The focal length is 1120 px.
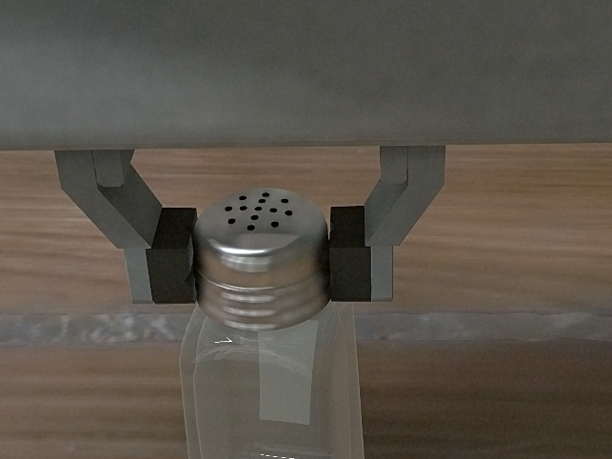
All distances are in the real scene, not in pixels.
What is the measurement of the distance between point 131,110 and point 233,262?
0.04m

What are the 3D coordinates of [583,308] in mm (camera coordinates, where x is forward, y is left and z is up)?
(440, -111, -31)

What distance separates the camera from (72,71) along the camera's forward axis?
21.9 centimetres

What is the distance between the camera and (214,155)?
54.7 cm

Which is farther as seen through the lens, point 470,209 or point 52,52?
point 470,209

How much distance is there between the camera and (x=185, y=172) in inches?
20.96

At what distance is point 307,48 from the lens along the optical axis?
215 millimetres

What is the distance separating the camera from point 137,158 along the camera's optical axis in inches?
21.43

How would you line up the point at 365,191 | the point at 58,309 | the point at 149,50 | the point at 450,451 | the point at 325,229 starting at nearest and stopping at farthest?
the point at 149,50 → the point at 325,229 → the point at 450,451 → the point at 58,309 → the point at 365,191

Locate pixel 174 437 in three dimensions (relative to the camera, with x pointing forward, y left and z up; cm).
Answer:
(38.0, 4.4, -7.0)

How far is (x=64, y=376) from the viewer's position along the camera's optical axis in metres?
0.41

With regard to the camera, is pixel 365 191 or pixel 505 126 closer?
pixel 505 126

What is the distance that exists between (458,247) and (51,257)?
6.76 inches

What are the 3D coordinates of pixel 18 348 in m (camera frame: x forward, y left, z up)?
(0.421, 0.107, -0.044)

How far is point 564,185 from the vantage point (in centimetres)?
52.3

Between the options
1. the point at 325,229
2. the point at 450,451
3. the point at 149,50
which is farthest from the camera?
the point at 450,451

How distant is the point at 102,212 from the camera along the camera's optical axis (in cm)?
24.7

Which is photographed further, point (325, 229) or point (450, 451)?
point (450, 451)

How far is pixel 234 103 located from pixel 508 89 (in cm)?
5.4

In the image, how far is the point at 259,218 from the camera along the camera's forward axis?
0.825ft

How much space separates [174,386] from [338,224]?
0.16 m

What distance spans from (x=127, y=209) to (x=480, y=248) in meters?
0.25

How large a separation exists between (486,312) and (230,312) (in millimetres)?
206
